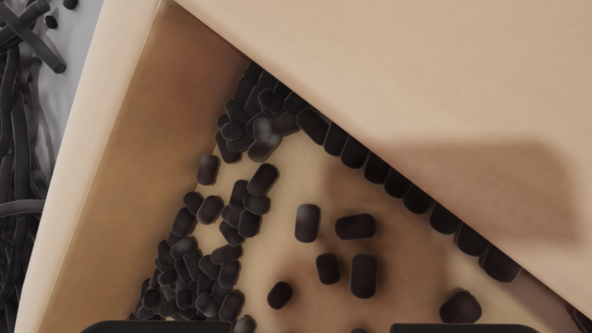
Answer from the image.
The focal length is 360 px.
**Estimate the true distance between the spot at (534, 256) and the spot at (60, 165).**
38.6 centimeters

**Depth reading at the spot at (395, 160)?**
12.3 centimeters

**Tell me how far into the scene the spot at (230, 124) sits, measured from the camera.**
26.5 centimeters

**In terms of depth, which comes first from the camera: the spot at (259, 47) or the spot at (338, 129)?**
The spot at (259, 47)

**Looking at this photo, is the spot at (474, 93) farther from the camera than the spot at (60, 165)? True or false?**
False

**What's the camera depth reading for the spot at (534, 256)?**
10.0 centimeters

